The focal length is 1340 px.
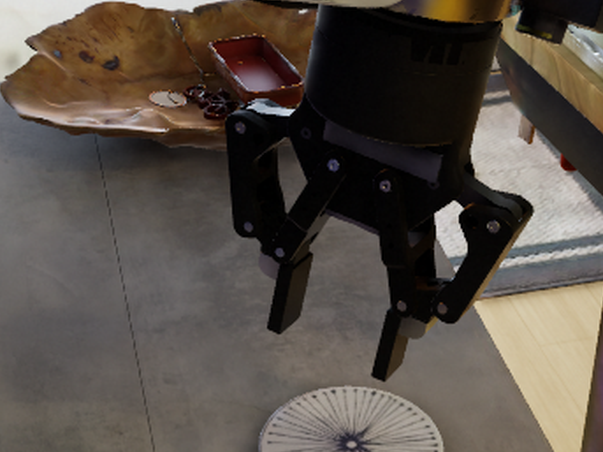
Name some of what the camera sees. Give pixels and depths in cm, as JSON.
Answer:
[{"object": "red toy wagon", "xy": [271, 71], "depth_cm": 107.9}, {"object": "dark red trinket", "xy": [199, 97], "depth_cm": 109.1}]

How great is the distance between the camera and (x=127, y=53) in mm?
1129

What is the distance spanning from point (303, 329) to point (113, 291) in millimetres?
133

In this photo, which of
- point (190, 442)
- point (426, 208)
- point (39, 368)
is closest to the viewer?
point (426, 208)

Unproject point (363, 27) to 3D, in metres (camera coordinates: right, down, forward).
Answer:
(0.024, -0.077, 0.521)

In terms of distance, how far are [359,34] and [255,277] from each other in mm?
398

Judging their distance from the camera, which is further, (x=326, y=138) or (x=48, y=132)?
(x=48, y=132)

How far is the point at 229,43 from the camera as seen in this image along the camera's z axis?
1.090 m

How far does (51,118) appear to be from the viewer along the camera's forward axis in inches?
39.52

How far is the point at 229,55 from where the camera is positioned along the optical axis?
43.11 inches

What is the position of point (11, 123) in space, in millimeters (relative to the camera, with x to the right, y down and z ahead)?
(-235, -82, 1087)

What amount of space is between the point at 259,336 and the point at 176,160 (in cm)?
23.5

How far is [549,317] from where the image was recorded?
213.5 centimetres

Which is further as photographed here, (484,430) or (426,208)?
(484,430)

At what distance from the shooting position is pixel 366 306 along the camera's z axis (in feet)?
2.864

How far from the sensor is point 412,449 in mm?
743

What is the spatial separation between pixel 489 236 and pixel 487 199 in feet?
0.053

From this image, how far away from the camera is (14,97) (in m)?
1.025
